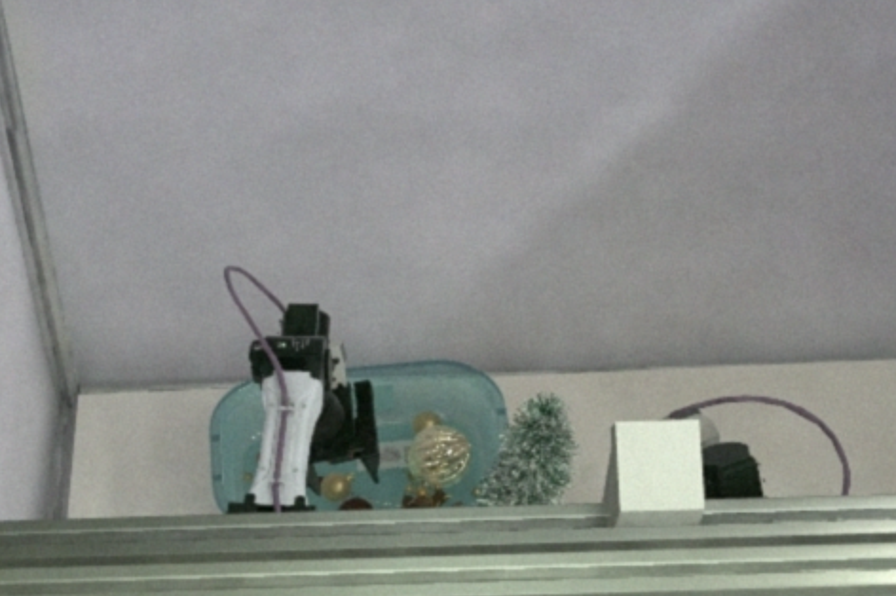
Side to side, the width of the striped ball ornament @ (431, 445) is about 8 cm.
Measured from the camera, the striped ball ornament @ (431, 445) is 232 cm away.
